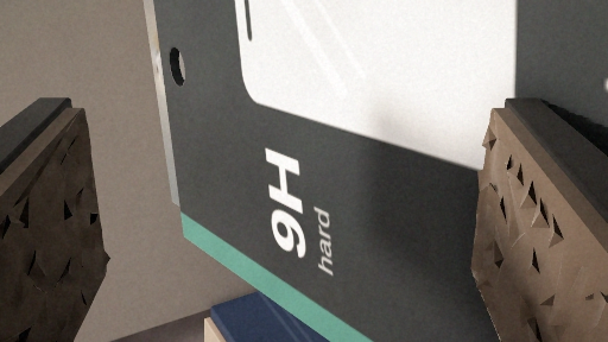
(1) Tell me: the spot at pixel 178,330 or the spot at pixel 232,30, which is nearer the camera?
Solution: the spot at pixel 232,30
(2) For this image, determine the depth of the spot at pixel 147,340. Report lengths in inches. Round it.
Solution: 58 inches
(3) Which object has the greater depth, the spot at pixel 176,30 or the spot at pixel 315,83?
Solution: the spot at pixel 176,30
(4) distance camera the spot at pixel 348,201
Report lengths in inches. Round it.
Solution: 5 inches
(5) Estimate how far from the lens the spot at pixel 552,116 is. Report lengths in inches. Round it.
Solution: 3 inches
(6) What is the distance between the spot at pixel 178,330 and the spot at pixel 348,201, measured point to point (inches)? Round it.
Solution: 57 inches
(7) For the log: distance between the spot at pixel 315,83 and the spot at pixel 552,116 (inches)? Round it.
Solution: 2 inches
